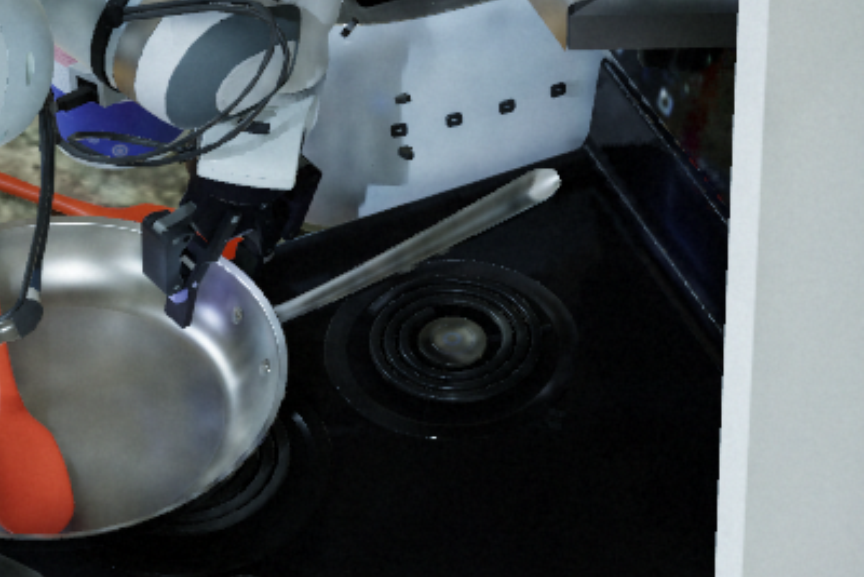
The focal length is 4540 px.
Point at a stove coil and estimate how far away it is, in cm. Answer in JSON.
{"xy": [450, 390], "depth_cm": 307.1}
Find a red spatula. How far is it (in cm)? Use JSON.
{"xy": [16, 437], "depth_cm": 302.0}
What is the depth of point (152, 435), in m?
3.047
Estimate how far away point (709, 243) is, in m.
3.085
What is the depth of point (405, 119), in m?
3.201
